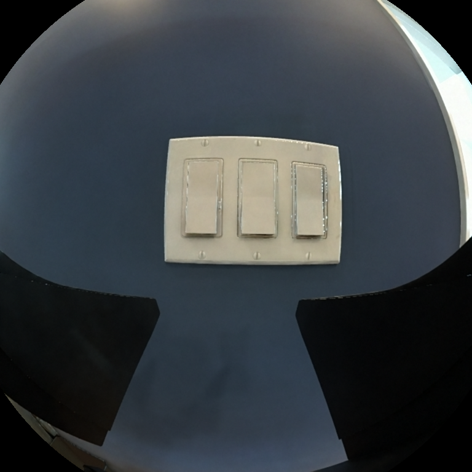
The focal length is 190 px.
end-effector offset to the wall light switch near (233, 152) ... right by 0.003 m, then up by 0.076 m, then forward by 0.098 m
L/R offset from the gripper to the switch paddle near (303, 175) ... right by 0.063 m
jaw tip to the surface at (330, 257) distance ... 0.113 m
